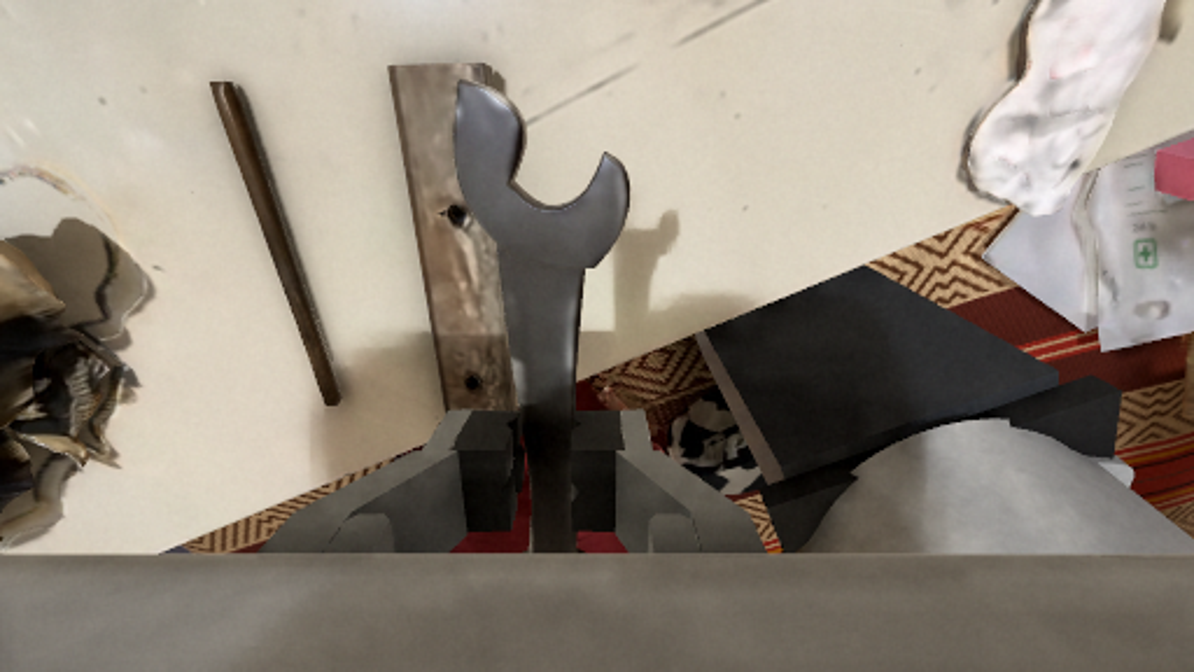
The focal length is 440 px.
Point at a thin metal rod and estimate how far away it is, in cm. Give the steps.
Pixel: (299, 311)
Endpoints: (221, 81), (332, 405)
Size in the image = sqrt((332 - 221)^2 + (405 - 81)^2) = 342 px
Actual size: about 12.5 cm
Depth = focal length * actual size / size in the image = 440 * 12.5 / 342 = 16.1 cm
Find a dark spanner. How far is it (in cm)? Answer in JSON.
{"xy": [539, 316], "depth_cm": 8.0}
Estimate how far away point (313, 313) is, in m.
0.187
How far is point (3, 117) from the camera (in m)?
0.150
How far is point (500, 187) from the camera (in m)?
0.069
